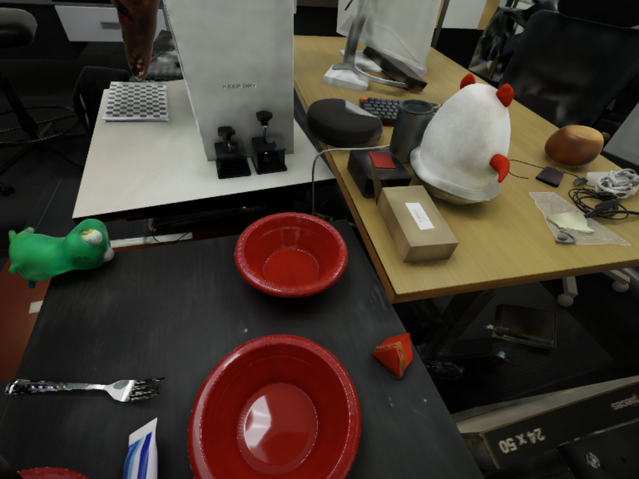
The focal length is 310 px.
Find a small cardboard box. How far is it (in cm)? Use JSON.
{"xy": [416, 213], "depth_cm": 54.2}
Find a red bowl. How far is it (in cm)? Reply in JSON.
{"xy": [295, 254], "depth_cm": 54.3}
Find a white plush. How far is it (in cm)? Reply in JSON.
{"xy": [476, 127], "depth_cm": 53.2}
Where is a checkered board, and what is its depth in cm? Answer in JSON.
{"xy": [131, 96], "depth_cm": 112.7}
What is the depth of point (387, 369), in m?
0.413
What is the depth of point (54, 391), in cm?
35.9
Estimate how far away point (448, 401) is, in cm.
108.8
